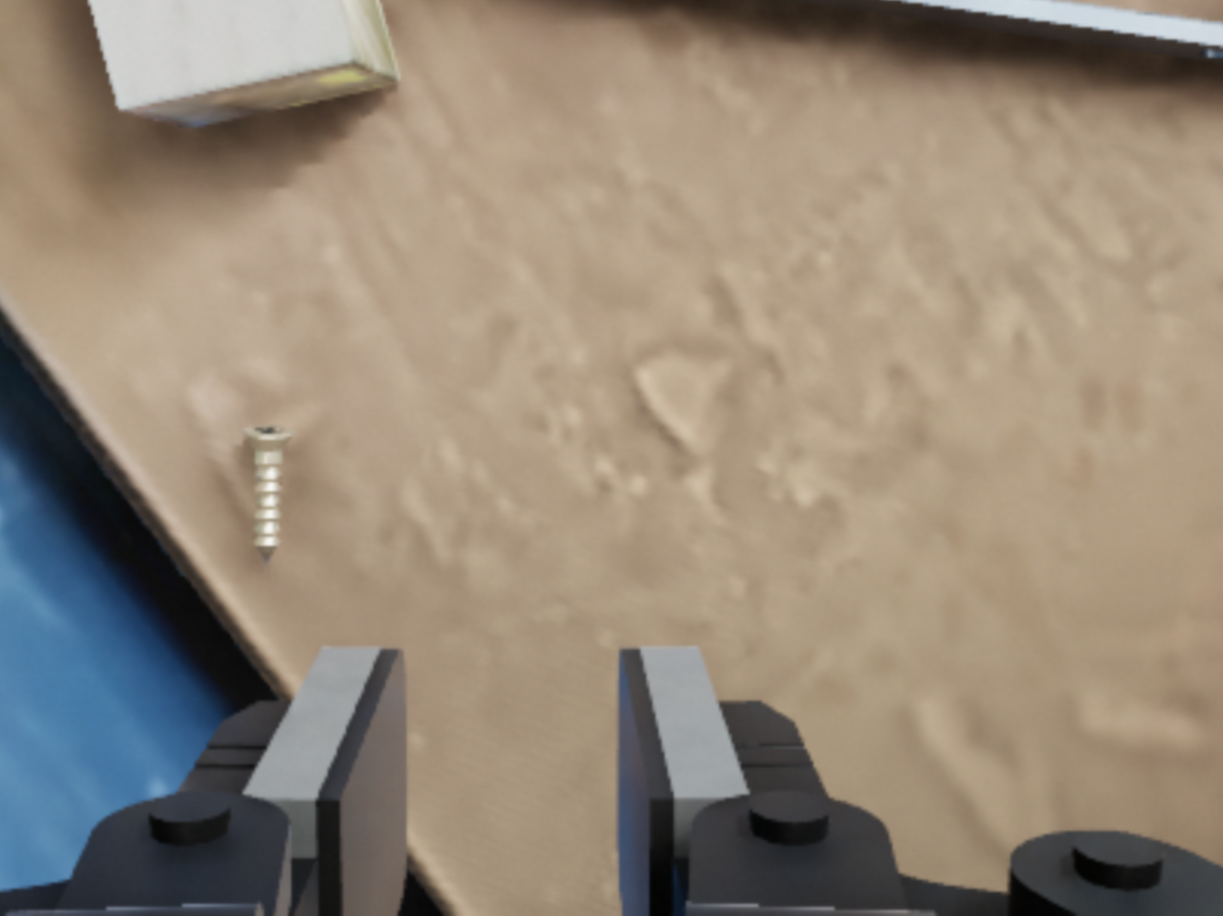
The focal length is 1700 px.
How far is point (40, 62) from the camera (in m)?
0.236
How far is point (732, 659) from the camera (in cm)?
23.0
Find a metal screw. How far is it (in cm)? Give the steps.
Location: (271, 459)
Edge pixels: (268, 424), (268, 561)
Apparent size = 561 - 424 = 137 px
Real size ≈ 1.9 cm
Distance from the camera = focal length × real size / apparent size = 1700 × 1.9 / 137 = 23.6 cm
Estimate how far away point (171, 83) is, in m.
0.212
